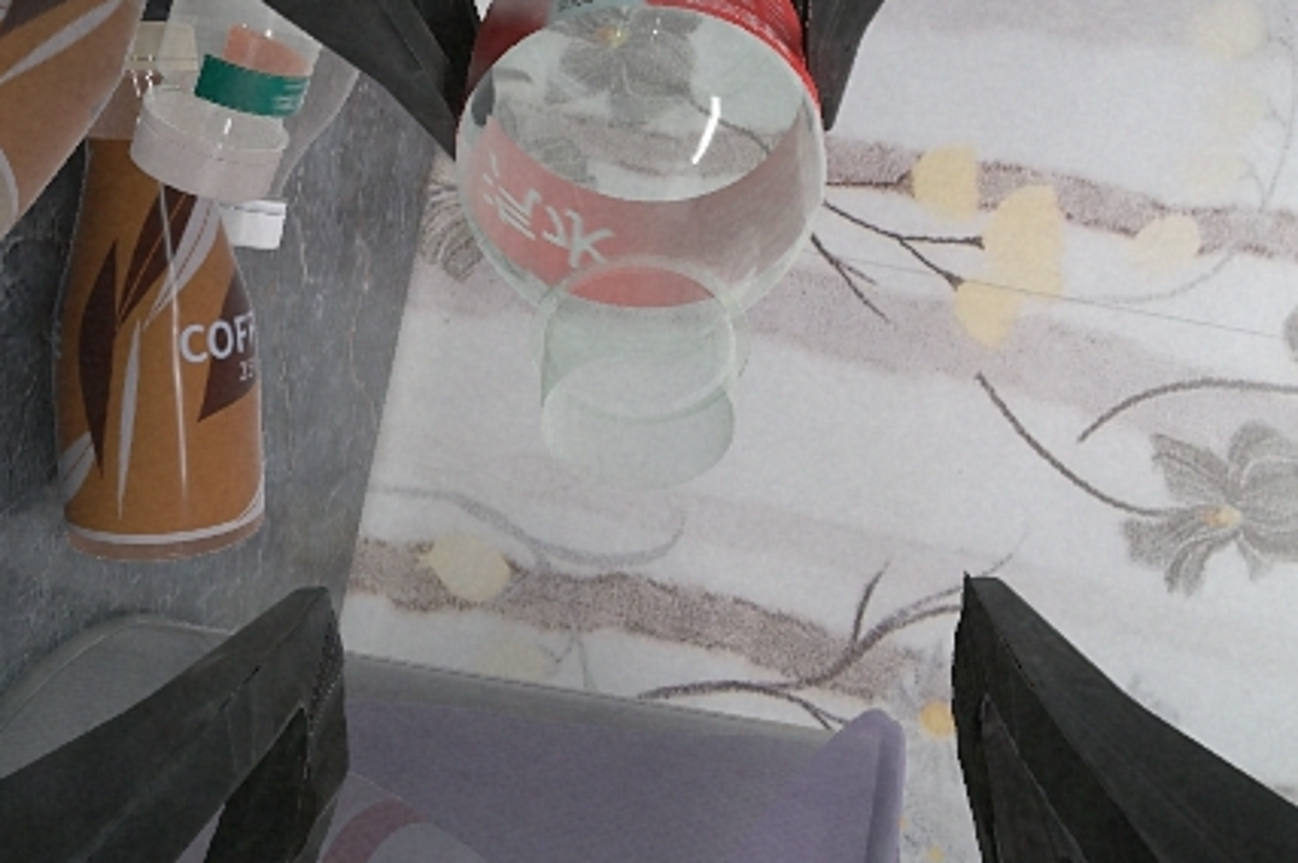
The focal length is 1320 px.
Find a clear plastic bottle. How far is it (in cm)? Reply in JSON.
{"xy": [576, 104], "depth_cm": 19.4}
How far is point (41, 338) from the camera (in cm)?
41.0
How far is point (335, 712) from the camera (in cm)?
15.2
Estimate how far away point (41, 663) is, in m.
0.44
